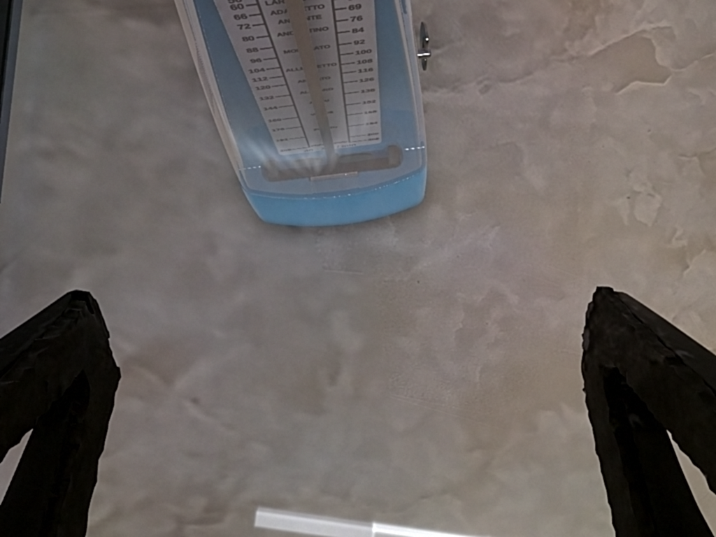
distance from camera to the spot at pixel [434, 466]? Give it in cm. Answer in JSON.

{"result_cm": 28.9}

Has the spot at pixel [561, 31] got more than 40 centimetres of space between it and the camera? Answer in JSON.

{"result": false}

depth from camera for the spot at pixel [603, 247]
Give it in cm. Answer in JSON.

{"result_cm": 28.2}

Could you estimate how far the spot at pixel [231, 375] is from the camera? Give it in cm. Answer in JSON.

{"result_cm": 28.7}

